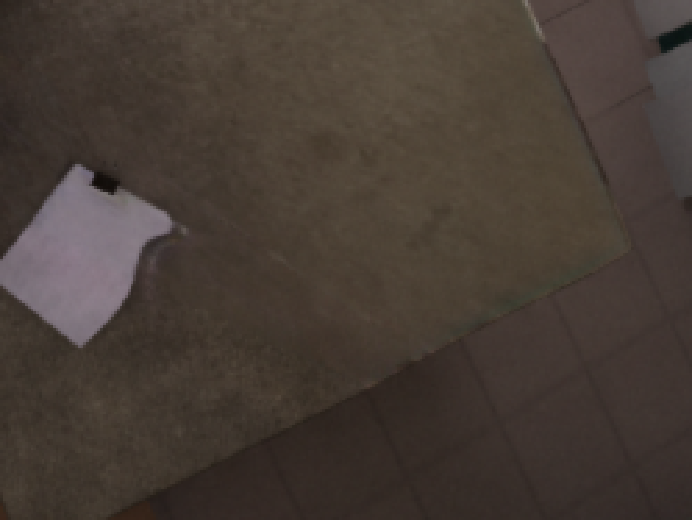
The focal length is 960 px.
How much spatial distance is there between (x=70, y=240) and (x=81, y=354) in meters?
0.189

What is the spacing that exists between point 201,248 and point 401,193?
386mm

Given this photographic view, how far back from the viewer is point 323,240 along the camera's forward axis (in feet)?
5.689

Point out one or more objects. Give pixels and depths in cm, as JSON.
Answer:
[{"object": "white paper sheet", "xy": [79, 293], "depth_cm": 155.2}]

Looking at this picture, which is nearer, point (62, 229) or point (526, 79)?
point (62, 229)

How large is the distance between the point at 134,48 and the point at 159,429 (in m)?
0.642

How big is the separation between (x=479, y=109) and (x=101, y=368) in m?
0.835

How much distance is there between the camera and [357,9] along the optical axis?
1748 mm

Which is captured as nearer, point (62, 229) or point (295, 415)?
point (62, 229)

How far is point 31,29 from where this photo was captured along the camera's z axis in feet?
4.934

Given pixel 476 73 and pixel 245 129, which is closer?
pixel 245 129

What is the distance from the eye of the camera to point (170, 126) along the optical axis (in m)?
1.611

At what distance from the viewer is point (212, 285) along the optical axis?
65.01 inches

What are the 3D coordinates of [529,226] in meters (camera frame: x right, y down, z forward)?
(0.325, -0.066, 1.903)

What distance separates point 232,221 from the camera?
1662 mm

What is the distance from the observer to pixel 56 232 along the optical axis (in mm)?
1528

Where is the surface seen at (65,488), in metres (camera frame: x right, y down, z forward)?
(-0.453, 0.374, 1.558)

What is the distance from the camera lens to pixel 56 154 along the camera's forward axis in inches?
60.23
